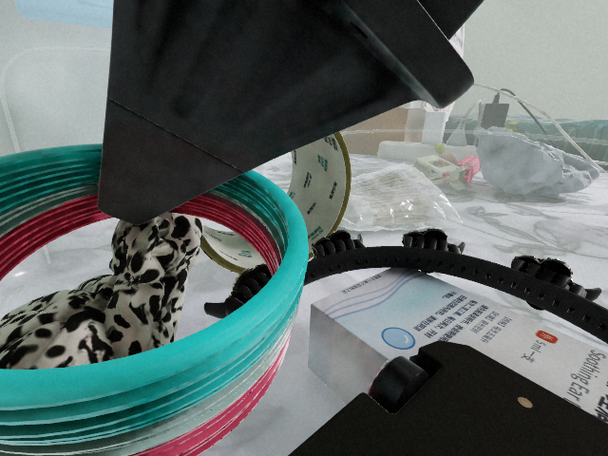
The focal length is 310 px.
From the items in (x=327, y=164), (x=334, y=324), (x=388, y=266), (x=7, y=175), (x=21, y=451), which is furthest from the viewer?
(x=327, y=164)

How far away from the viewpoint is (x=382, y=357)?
74 millimetres

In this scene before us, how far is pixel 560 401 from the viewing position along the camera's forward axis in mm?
47

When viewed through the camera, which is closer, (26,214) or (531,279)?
(26,214)

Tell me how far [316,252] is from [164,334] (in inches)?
2.14

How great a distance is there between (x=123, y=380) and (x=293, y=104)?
4.7cm

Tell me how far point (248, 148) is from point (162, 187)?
0.077ft

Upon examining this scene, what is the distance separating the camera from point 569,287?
96 millimetres

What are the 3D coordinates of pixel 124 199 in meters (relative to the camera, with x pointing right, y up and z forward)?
(-0.043, 0.007, 0.072)

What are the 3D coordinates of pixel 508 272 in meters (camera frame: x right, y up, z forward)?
(0.064, -0.014, 0.101)

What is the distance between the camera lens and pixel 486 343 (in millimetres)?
80

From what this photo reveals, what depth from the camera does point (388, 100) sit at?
5.2 centimetres

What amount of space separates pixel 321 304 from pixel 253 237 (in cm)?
2.9

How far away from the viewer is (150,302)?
0.272ft

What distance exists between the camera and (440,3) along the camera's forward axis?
35 millimetres

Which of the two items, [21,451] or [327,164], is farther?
[327,164]

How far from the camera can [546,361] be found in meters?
0.075

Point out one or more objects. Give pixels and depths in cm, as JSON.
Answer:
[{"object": "black headband", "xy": [558, 284], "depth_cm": 9.4}]
